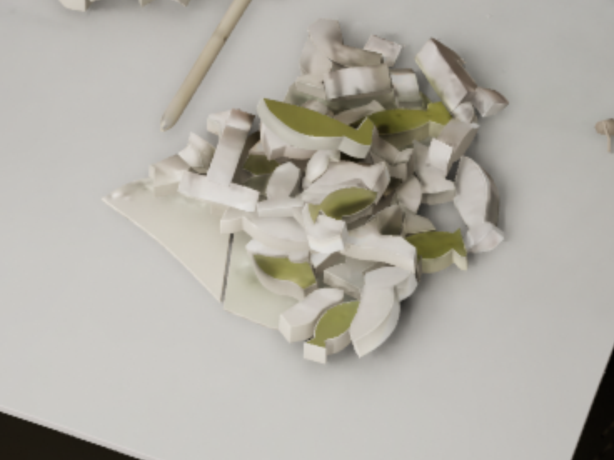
| the spot at [299, 424] camera depth | 829 mm |
| range to the spot at [473, 397] | 839 mm |
| lens-to-spot at [598, 264] distance | 892 mm |
| depth to the spot at [501, 282] | 883 mm |
| estimated depth of the spot at [5, 174] | 926 mm |
